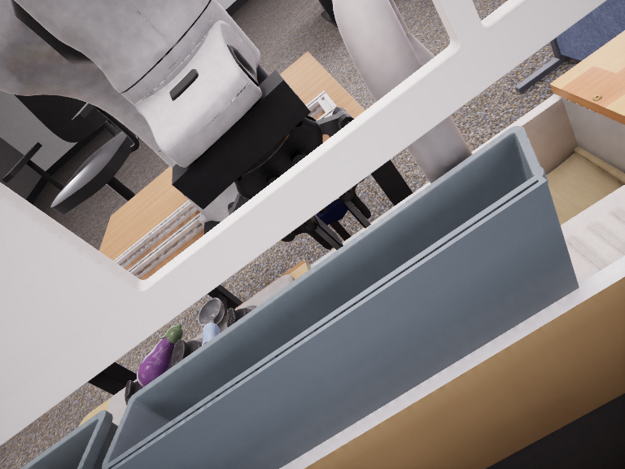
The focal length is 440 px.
camera depth of the utensil at (205, 317) ... 526 millimeters.
depth reading for the spot at pixel (12, 405) ... 171 millimeters.
the spot at pixel (85, 378) depth estimate ... 171 millimeters.
3D dist the spot at pixel (410, 150) to the utensil at (205, 317) ... 384 millimeters.
nearest to cam (the spot at pixel (588, 434)|the spot at pixel (410, 150)) ... The spot at pixel (410, 150).
